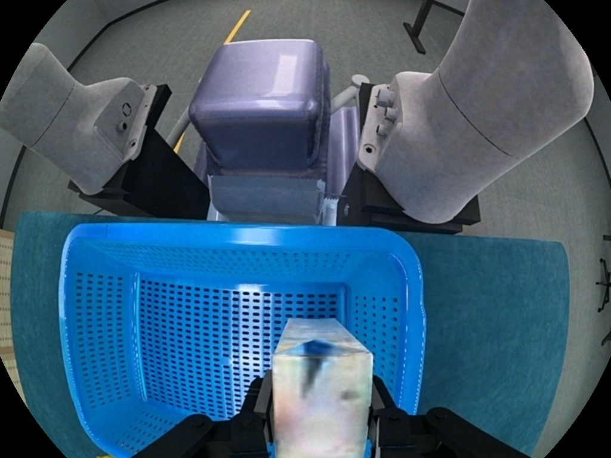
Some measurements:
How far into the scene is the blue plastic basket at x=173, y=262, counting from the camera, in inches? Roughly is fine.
Roughly 7 in

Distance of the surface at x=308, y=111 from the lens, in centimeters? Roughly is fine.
Roughly 28 cm

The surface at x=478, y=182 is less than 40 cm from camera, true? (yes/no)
Yes

